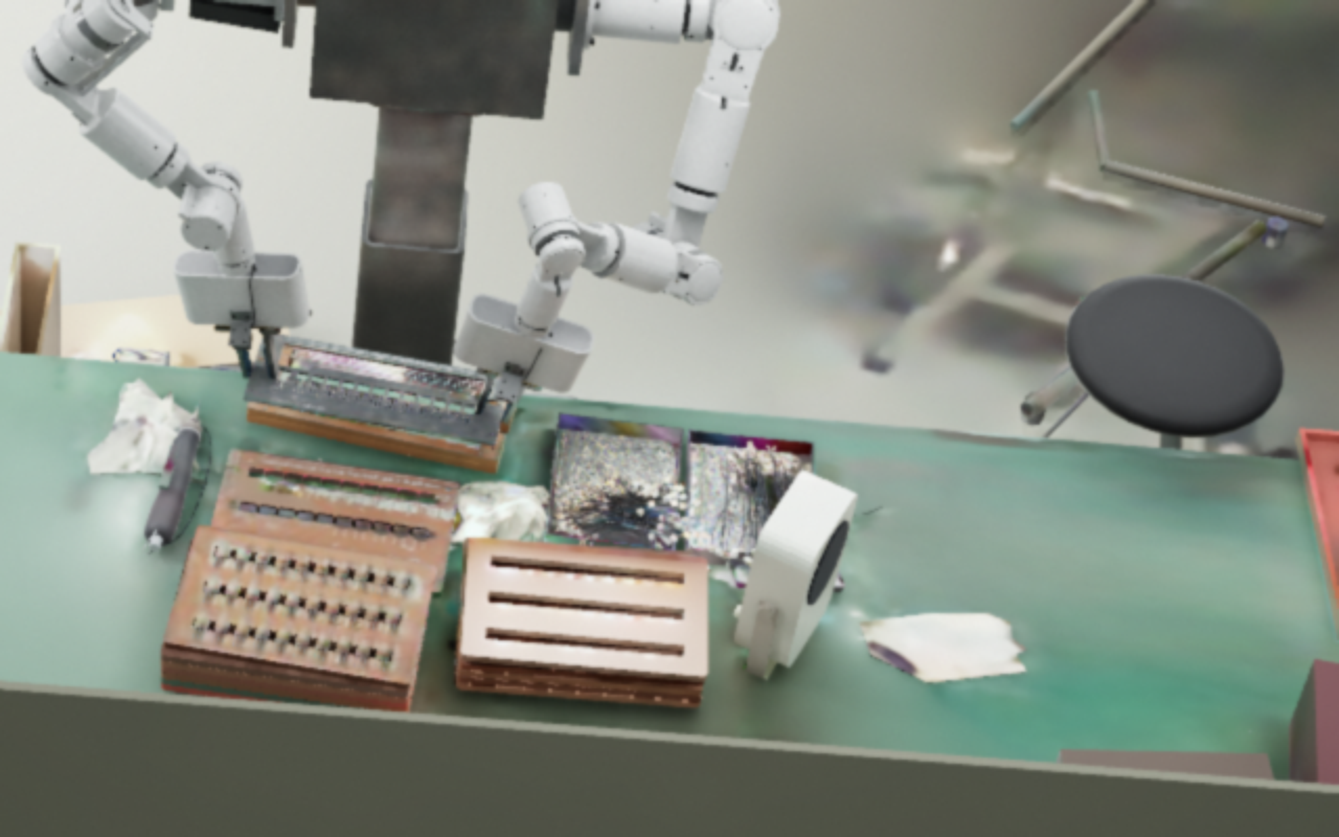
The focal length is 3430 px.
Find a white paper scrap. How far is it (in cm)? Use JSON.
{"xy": [932, 637], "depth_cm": 438.2}
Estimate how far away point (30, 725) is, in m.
3.749
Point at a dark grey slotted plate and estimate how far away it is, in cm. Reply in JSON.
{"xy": [486, 434], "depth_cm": 443.2}
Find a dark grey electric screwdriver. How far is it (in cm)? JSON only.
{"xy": [189, 440], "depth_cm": 442.1}
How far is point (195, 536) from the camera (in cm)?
425.3
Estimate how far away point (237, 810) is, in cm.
385.3
